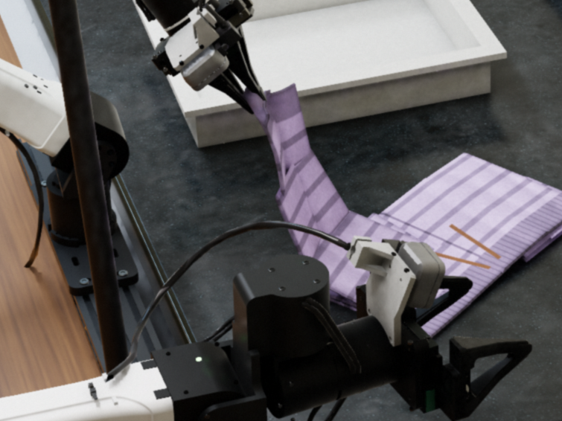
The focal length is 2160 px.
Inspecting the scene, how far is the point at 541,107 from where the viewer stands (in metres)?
2.401

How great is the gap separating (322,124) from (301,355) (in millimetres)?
758

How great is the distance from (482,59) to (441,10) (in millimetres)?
166

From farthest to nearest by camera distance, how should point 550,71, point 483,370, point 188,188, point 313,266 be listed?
point 550,71
point 188,188
point 483,370
point 313,266

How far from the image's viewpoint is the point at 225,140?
2.373 meters

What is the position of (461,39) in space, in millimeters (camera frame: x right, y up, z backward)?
(207, 196, -2476)

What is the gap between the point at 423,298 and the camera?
1687 millimetres

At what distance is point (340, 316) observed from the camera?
6.911ft

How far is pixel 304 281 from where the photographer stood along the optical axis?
1.653m

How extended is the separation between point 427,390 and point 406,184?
1.984 ft

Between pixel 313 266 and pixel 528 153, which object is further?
pixel 528 153

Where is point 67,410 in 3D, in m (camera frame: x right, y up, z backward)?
(-0.163, -0.152, -1.642)

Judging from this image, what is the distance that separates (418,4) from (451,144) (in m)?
0.305

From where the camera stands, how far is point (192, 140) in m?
2.384

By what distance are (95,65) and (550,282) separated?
66.9 centimetres

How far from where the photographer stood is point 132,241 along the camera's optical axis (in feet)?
7.488

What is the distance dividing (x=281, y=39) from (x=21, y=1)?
43.8cm

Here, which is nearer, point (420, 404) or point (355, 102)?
point (420, 404)

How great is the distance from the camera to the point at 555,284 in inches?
83.89

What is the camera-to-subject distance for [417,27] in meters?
2.552

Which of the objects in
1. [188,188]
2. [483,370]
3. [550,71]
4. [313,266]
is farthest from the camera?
[550,71]

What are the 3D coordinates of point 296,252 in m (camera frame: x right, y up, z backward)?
(0.016, -0.043, -2.198)

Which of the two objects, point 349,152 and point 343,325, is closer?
point 343,325
